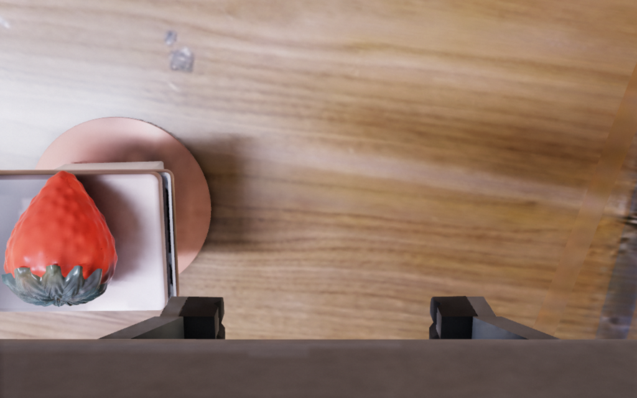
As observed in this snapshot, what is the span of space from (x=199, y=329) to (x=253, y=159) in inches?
7.90

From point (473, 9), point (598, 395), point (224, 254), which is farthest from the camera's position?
point (224, 254)

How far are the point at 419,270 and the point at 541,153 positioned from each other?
9.4 centimetres

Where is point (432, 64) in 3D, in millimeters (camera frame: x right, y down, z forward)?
(61, -72, 361)

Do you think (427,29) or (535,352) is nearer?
(535,352)

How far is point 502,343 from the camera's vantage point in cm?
13.9

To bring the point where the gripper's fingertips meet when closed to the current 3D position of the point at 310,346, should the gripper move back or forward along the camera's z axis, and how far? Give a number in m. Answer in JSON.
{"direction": "back", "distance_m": 0.059}

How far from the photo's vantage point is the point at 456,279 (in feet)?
1.27

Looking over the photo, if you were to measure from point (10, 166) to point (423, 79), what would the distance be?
229mm

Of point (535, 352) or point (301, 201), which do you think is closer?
point (535, 352)

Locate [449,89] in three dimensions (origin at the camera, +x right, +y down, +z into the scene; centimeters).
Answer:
(7.1, -5.9, 36.4)

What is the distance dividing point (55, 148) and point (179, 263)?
9.1cm

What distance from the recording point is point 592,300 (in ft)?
1.29

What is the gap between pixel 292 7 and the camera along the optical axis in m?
0.35

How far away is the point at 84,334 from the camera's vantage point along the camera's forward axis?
15.29 inches

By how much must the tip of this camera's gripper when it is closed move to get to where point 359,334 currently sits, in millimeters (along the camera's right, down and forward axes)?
(22, 45, 198)

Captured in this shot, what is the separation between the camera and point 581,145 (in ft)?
1.22

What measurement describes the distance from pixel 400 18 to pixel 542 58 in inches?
3.13

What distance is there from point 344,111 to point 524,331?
21.9 centimetres

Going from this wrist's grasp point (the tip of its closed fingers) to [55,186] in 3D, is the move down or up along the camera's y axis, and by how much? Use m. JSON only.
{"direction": "up", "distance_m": 0.040}

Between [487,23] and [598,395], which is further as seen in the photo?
[487,23]

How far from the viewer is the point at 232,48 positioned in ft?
1.17

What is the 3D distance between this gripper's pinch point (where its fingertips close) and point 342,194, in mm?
183

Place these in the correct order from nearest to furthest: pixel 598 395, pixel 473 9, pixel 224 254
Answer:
pixel 598 395
pixel 473 9
pixel 224 254

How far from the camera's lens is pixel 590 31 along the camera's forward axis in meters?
0.36

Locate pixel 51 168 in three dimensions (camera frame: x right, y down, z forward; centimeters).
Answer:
(-14.3, -1.6, 36.0)

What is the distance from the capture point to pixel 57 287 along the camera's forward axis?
9.99 inches
